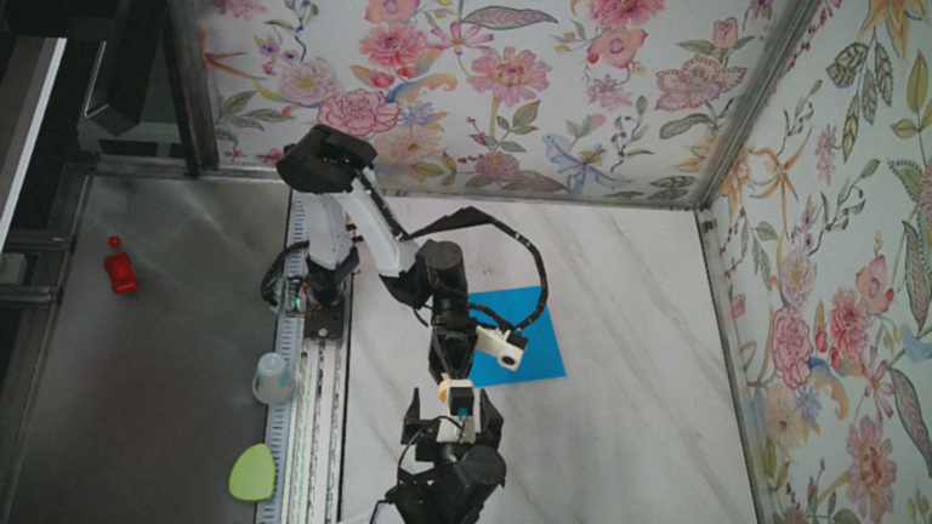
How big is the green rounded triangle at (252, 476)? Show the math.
True span ≈ 9.3 cm
Edges: (252, 446), (252, 501)
Span in pixels = 501 − 446 = 55 px
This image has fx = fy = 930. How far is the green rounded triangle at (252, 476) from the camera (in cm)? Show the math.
Depth = focal length × true span / span in pixels = 930 × 9.3 / 55 = 157.3 cm
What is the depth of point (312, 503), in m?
1.524
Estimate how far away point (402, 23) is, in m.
1.611
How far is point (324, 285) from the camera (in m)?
1.606
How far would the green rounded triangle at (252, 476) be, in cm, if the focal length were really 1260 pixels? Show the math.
Depth = focal length × true span / span in pixels = 1260 × 9.3 / 55 = 213.1 cm
